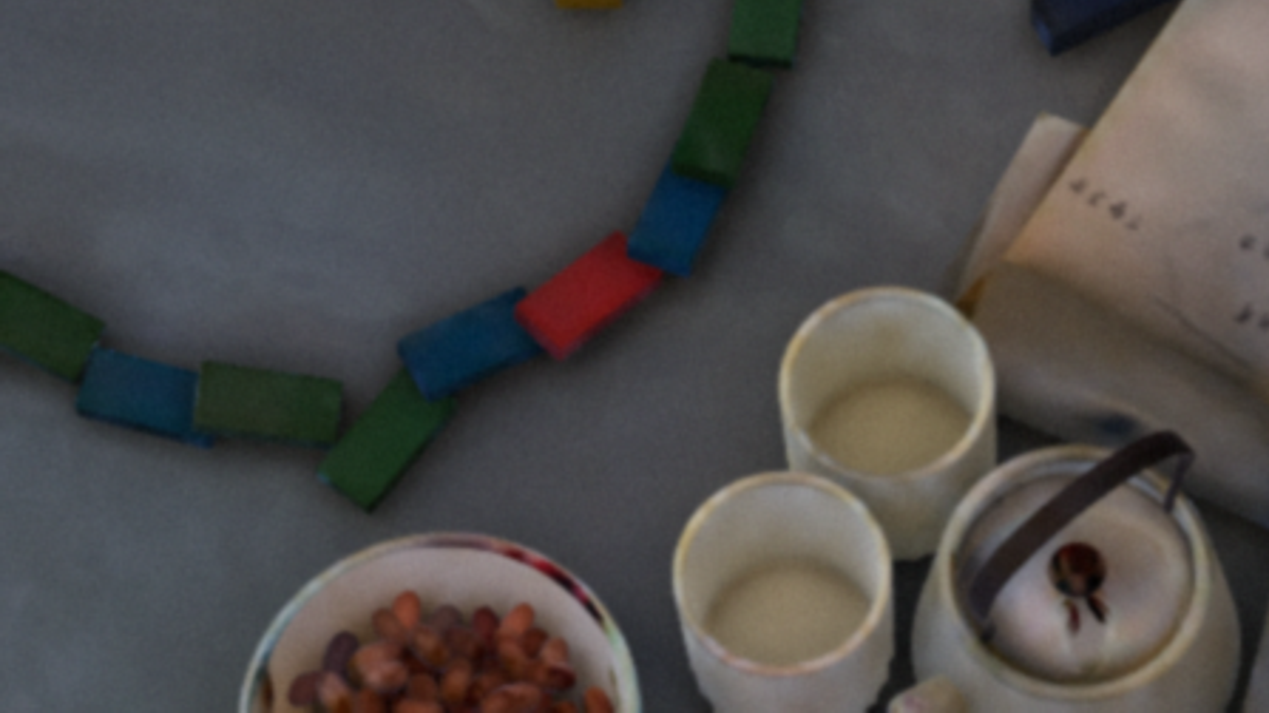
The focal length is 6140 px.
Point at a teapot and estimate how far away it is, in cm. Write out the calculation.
Location: (966, 677)
Edges: (929, 570), (1223, 570)
Apparent size = 1223 − 929 = 294 px
Real size ≈ 8.6 cm
Distance = focal length × real size ÷ apparent size = 6140 × 8.6 ÷ 294 = 179.6 cm
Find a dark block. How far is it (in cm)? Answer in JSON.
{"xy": [1057, 21], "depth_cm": 193.0}
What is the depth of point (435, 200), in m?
1.928
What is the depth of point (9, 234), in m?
1.927
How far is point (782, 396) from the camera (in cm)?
182.3
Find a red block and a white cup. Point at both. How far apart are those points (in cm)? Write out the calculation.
Red block: at (600, 282), depth ≈ 190.2 cm
White cup: at (762, 603), depth ≈ 186.3 cm
Offset across the image ≈ 10.9 cm
Depth offset = 190.2 − 186.3 = 3.9 cm
Distance = √(offset across the image² + depth offset²) = √(10.9² + 3.9²) = 11.6 cm
